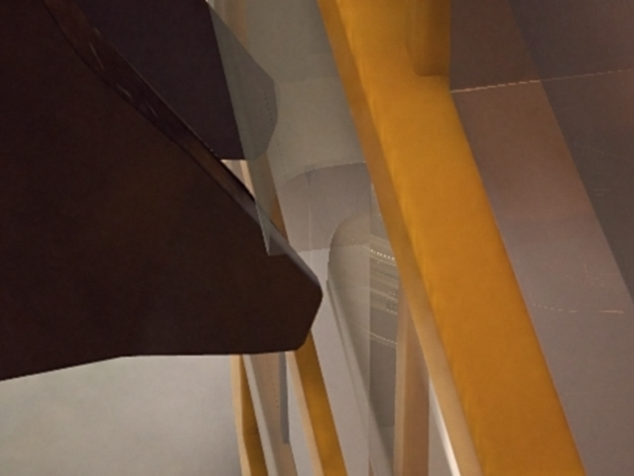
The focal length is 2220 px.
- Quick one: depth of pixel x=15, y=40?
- About 26.3 centimetres.
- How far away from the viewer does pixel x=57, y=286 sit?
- About 29.8 centimetres.
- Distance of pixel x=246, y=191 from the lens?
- About 31.0 centimetres.
